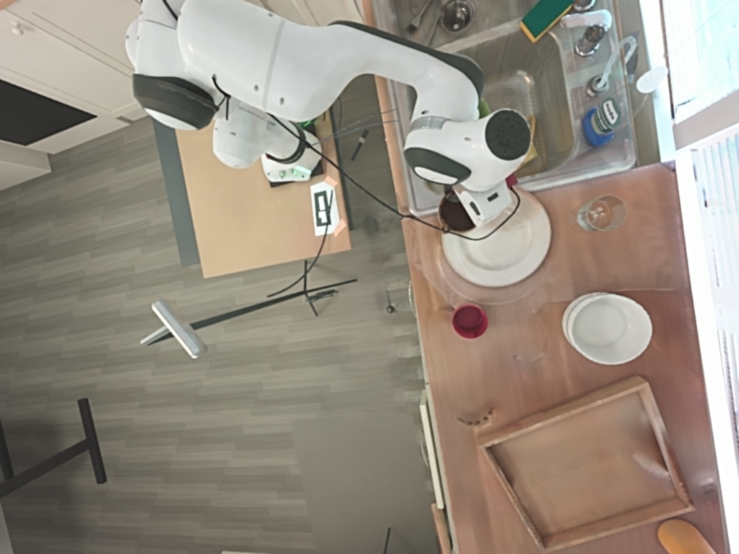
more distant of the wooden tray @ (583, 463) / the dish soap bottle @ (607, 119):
wooden tray
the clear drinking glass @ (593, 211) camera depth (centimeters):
73.7
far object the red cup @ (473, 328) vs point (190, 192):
point (190, 192)
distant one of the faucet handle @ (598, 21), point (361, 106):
point (361, 106)
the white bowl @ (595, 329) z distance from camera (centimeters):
76.8
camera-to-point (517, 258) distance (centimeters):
82.6
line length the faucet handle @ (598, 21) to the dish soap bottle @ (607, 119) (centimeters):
20.2
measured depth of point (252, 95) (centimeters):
40.0
